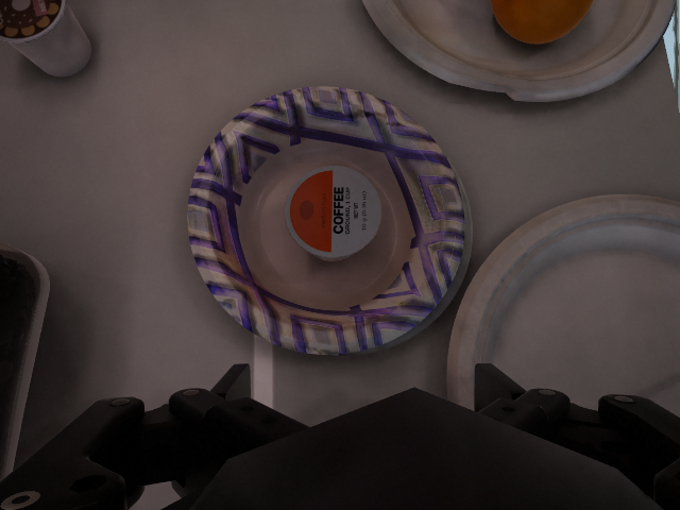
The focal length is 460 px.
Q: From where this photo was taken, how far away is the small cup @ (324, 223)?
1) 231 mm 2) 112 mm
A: 1)
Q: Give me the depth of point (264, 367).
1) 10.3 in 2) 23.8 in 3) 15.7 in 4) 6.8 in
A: 1)
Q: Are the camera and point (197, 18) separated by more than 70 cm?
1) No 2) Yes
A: 1)
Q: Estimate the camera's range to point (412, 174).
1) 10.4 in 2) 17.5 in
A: 1)
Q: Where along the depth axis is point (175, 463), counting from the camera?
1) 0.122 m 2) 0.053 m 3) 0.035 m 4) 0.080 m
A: 1)
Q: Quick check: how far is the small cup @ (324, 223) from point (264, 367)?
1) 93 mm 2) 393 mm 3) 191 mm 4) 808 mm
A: 1)
